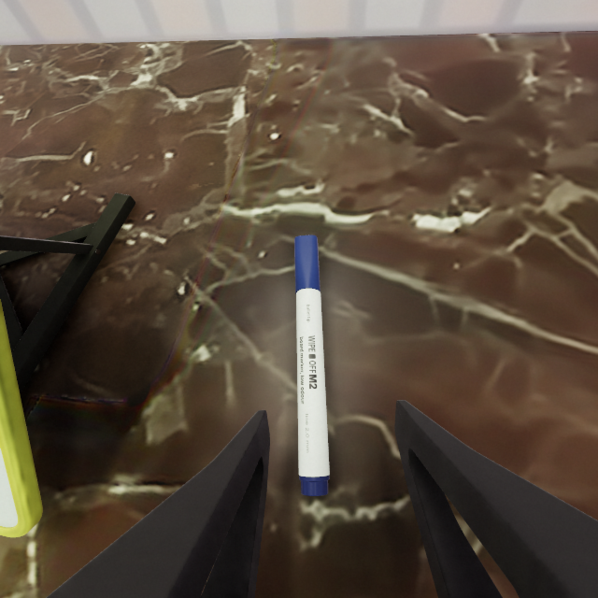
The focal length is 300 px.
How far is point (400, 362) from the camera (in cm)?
18.0
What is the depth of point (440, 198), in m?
0.226
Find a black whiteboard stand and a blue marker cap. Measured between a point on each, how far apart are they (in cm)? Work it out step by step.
Black whiteboard stand: pixel (60, 300), depth ≈ 20.2 cm
Blue marker cap: pixel (306, 267), depth ≈ 19.2 cm
Gap in the image plane ≈ 16.5 cm
Depth gap = 20.2 - 19.2 = 1.0 cm
Straight-line distance = sqrt(gap in the image plane^2 + depth gap^2) = sqrt(16.5^2 + 1.0^2) = 16.5 cm
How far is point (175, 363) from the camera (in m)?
0.189
